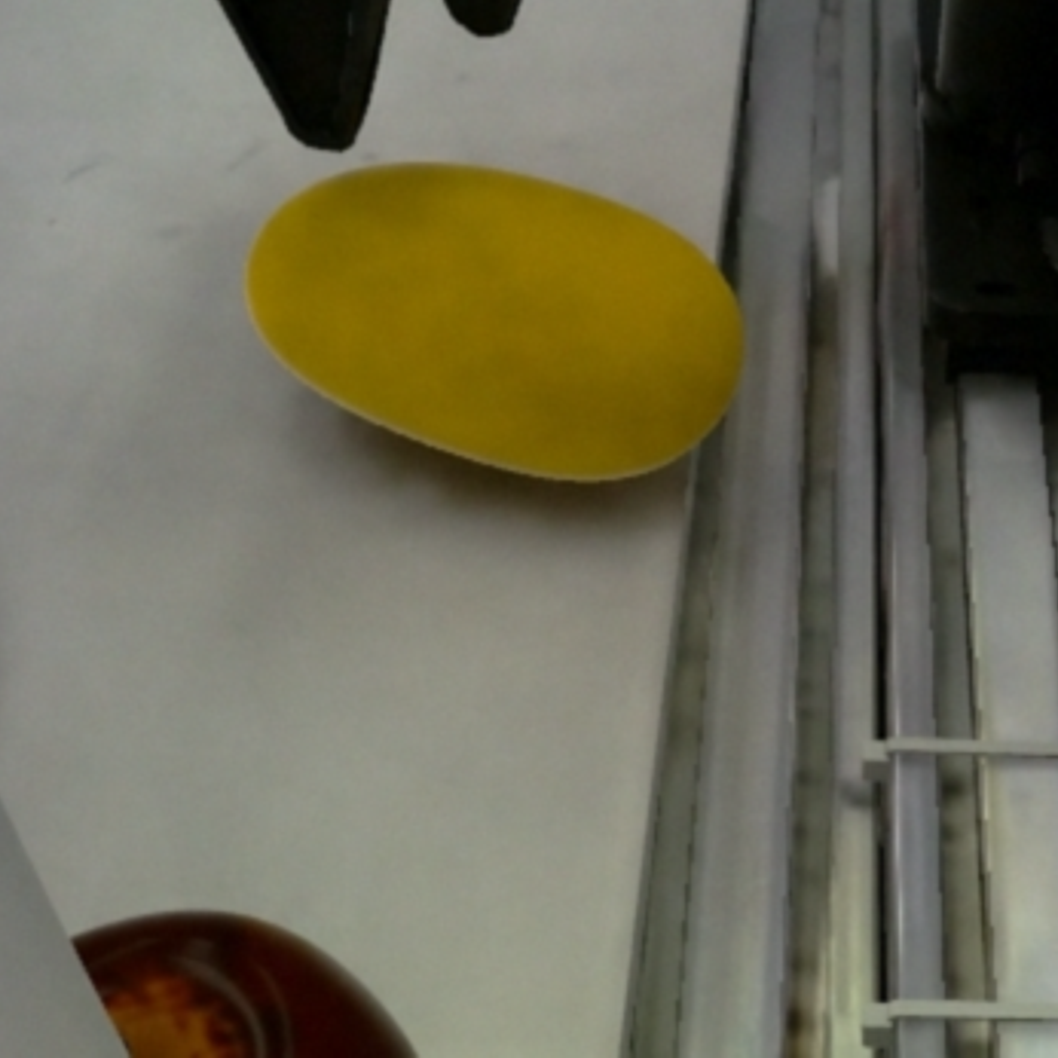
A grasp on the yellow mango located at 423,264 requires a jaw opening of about 6.8 cm.
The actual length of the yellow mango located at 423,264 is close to 11.9 cm.
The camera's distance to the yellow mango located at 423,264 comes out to 51.4 cm.
